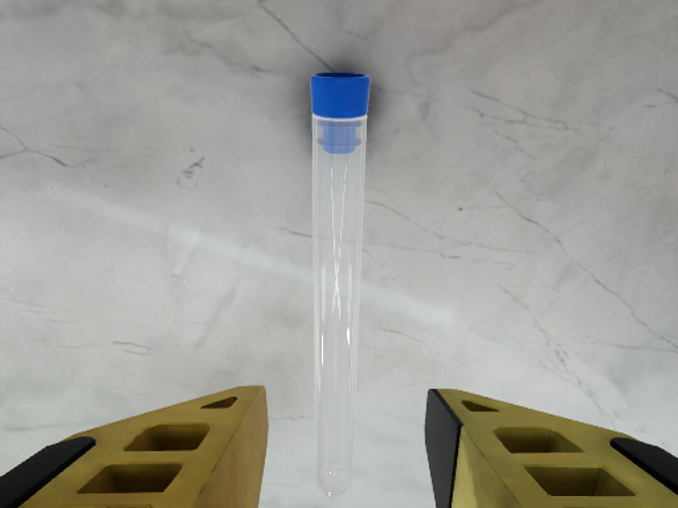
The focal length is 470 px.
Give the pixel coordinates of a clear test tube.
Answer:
[337, 213]

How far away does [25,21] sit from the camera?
0.413ft

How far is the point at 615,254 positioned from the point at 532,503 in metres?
0.129

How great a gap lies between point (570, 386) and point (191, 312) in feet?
0.480

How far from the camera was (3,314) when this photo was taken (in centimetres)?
16.6

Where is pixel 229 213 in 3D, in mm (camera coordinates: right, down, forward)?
(-35, -13, 150)

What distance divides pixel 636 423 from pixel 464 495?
15.8cm

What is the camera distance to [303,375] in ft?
0.589

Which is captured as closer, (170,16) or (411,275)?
(170,16)

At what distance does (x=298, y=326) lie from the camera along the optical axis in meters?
0.170

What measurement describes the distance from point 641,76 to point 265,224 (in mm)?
118

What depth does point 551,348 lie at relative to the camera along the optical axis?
0.175 m

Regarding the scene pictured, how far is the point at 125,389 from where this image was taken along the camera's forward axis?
0.596 feet

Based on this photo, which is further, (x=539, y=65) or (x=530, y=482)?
(x=539, y=65)

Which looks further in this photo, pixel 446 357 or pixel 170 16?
pixel 446 357

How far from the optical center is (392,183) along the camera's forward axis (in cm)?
14.6

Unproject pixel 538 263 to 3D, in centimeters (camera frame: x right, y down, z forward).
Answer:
(6.7, 0.3, 15.9)

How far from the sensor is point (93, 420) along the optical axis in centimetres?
18.8
